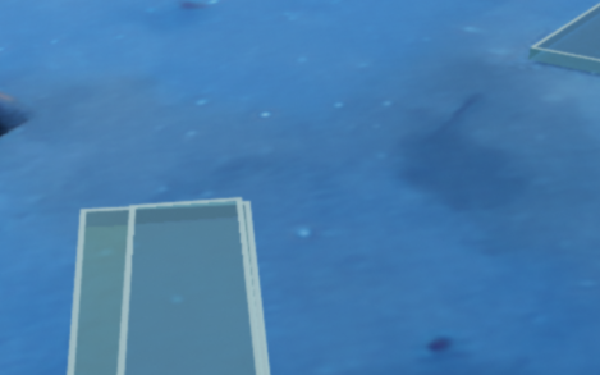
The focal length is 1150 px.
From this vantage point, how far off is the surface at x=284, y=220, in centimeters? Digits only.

34.4

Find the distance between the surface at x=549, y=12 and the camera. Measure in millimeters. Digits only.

482

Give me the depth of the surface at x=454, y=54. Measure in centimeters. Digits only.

44.6

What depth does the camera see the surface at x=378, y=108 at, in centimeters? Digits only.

40.7

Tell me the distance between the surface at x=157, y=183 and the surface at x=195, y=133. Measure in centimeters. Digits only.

3.4

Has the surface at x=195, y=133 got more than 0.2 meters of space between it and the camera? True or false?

true

